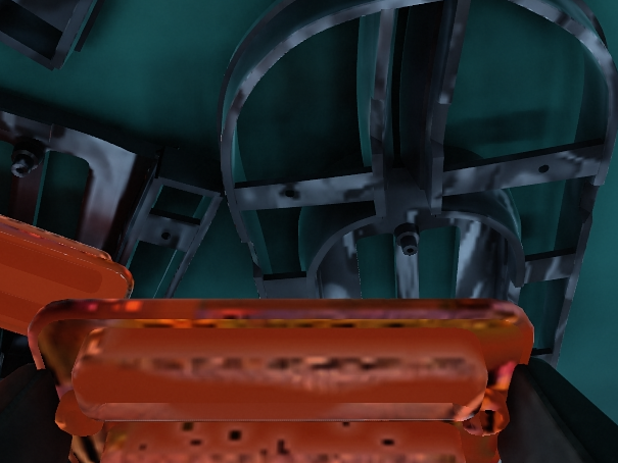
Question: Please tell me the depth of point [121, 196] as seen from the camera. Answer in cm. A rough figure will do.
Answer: 18 cm.

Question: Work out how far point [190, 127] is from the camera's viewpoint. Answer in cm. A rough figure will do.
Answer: 18 cm.

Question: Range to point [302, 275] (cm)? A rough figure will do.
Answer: 18 cm.

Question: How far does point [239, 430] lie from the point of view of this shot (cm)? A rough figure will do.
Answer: 9 cm.

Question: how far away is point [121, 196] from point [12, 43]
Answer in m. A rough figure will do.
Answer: 0.06 m.

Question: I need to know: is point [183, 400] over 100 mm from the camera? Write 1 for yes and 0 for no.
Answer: 0

